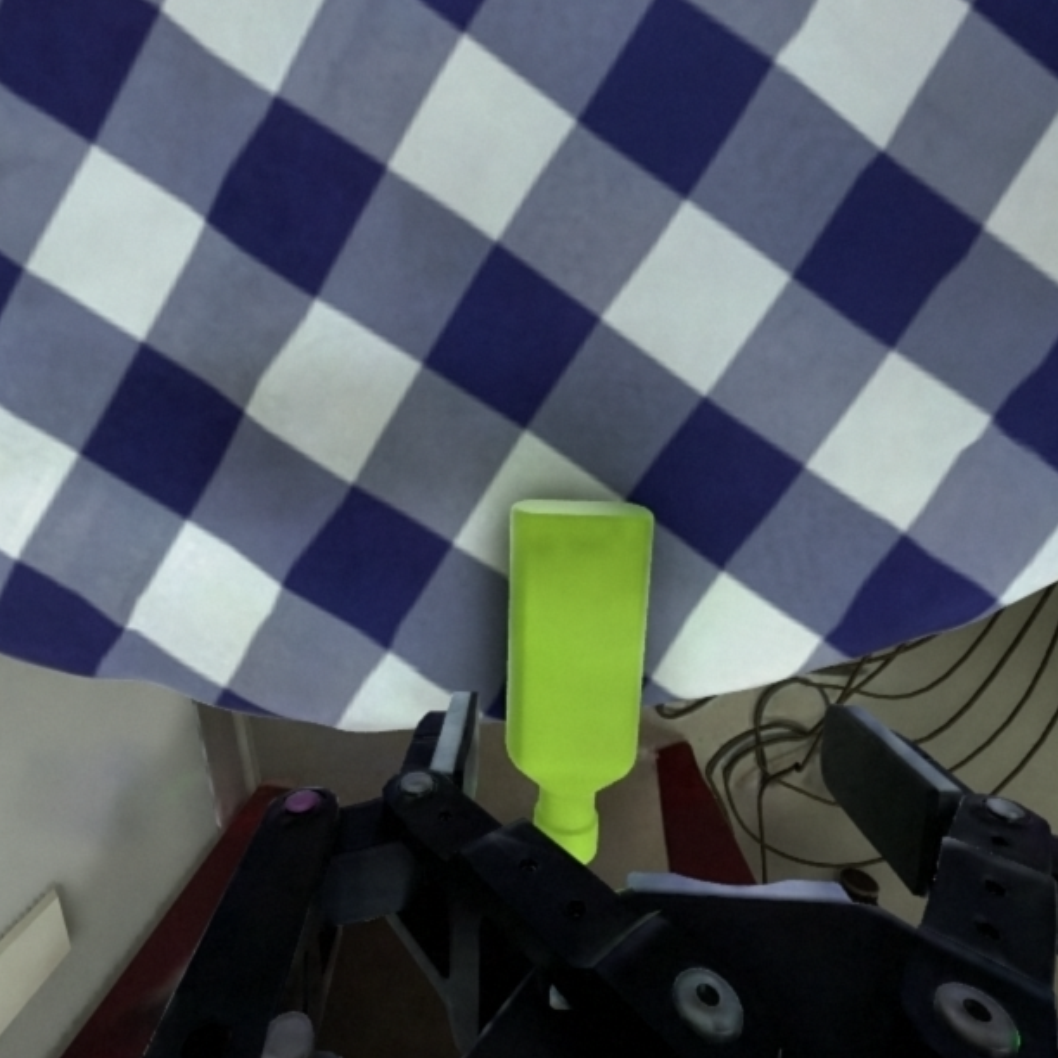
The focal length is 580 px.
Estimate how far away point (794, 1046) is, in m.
0.062
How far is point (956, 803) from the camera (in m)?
0.106
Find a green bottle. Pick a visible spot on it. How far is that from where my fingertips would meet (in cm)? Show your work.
Where the fingertips would meet: pixel (643, 710), depth ≈ 16.0 cm
Green bottle: pixel (564, 737), depth ≈ 17.6 cm
Forward = object depth - fingertip depth = 17.6 - 16.0 = 1.6 cm
Right of the fingertips ≈ -1.9 cm
Down from the fingertips ≈ 1.5 cm
Straight-line distance = √(forward² + right² + down²) = √(1.6² + (-1.9)² + 1.5²) = 2.9 cm
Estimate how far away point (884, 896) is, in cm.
104.2
